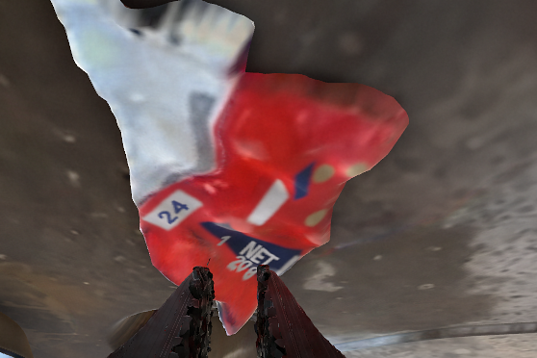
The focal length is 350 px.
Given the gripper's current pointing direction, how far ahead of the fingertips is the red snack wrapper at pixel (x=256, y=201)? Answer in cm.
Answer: 2.9 cm.
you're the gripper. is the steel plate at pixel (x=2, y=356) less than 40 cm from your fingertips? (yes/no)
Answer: Yes.
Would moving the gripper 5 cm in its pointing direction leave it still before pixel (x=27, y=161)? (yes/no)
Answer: No.
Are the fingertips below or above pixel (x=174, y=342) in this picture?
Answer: Above.
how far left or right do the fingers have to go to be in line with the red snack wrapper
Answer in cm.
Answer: 0.7 cm right.
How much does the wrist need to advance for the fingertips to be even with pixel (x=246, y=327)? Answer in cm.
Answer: 16.2 cm.
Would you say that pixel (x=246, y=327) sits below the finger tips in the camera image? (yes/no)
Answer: Yes.
